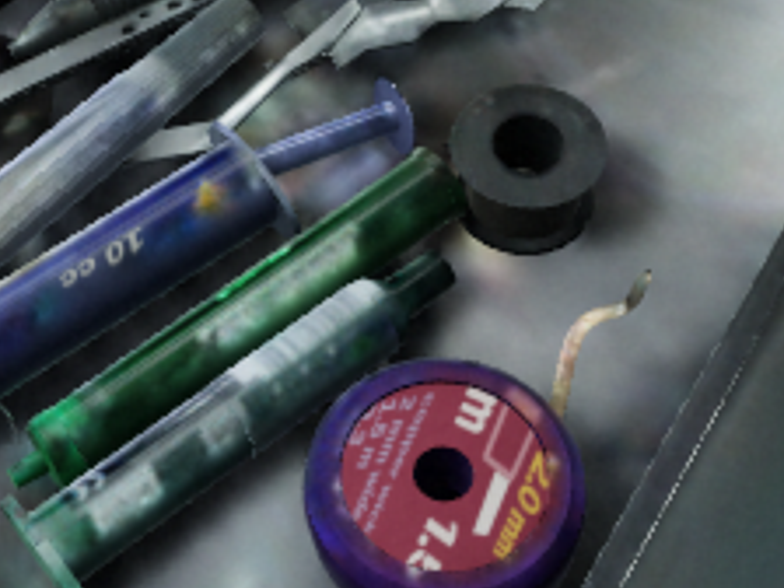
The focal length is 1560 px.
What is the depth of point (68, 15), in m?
0.354
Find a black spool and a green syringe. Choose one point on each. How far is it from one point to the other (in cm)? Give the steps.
Black spool: at (523, 145), depth ≈ 32.2 cm
Green syringe: at (148, 488), depth ≈ 28.1 cm
Offset in the image plane ≈ 9.8 cm
Depth offset = 32.2 - 28.1 = 4.1 cm
Total distance = √(offset in the image plane² + depth offset²) = √(9.8² + 4.1²) = 10.6 cm
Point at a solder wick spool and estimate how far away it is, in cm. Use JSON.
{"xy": [449, 505], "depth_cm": 27.0}
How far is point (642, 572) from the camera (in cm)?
22.7
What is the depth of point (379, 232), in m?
0.308
